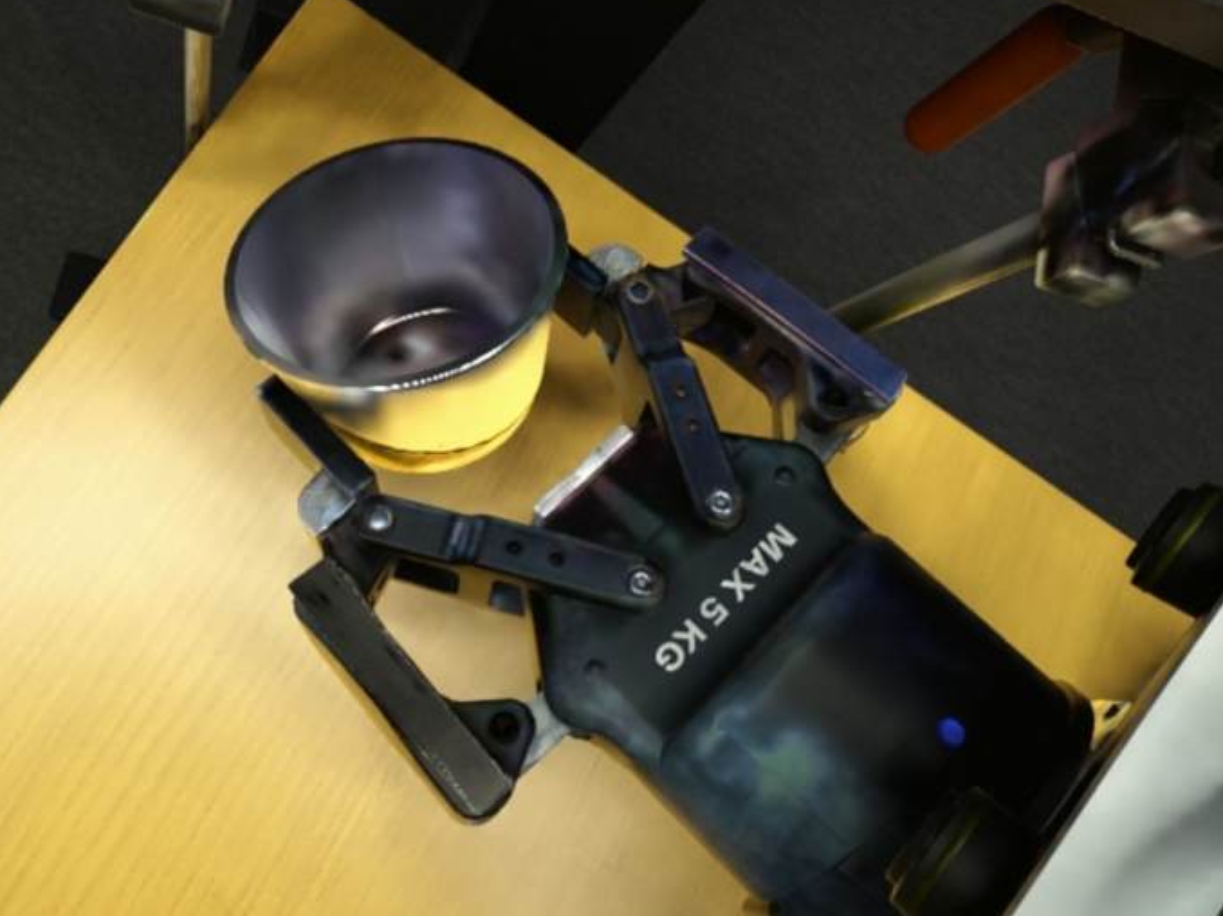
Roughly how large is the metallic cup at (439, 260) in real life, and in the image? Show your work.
Physical size ≈ 7.7 cm
Edges: (306, 402), (528, 167)
Apparent size = sqrt((528 - 306)^2 + (402 - 167)^2) = 323 px
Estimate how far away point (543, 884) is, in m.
0.307
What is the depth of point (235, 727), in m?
0.291
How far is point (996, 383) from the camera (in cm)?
131.6
